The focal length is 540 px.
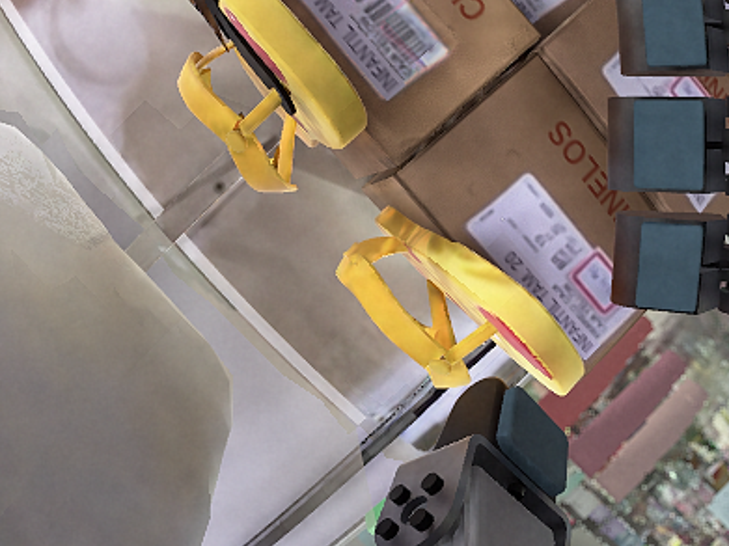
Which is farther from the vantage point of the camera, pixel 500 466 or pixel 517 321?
pixel 517 321

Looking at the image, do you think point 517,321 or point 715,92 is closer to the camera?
point 517,321

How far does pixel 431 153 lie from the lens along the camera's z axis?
0.513ft

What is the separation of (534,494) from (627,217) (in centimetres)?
7.2

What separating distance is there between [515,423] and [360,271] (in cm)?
10.6

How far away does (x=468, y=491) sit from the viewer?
0.09 meters

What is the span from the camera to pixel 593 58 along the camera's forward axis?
151 mm

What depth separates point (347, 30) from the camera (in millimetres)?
149

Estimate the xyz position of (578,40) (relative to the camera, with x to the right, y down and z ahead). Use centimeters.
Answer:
(6.7, -7.4, 15.0)

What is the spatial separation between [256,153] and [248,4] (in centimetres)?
5.5

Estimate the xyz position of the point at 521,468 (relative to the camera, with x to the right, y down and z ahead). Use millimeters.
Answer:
(30, 40, 100)

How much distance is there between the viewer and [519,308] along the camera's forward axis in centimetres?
12.8

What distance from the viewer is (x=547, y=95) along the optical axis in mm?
156

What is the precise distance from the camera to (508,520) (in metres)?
0.09

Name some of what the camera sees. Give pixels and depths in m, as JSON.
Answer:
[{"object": "yellow sandal", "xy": [560, 371], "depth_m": 0.134}, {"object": "black sandal hanger", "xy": [252, 53], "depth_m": 0.137}]

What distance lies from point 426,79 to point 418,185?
0.107 ft

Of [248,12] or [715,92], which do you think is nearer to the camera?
[248,12]

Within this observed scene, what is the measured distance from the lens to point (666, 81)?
15.5 centimetres
